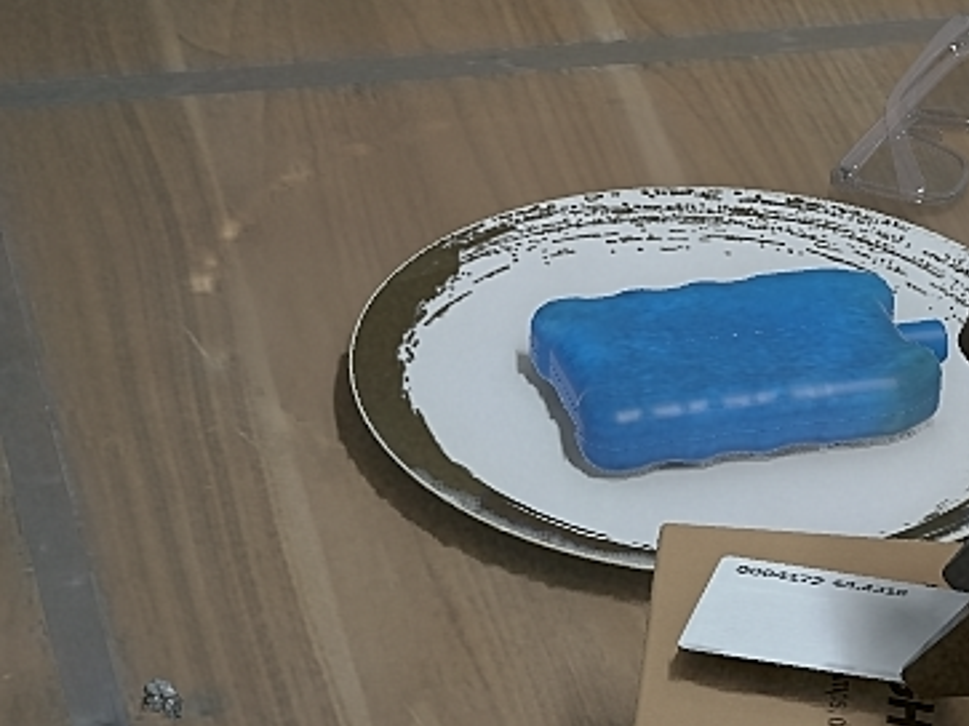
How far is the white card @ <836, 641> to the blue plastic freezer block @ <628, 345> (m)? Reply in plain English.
Approximately 0.30m.
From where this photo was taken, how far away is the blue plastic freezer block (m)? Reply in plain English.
1.89m from the camera.
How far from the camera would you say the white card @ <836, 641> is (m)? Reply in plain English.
That's 1.61m.
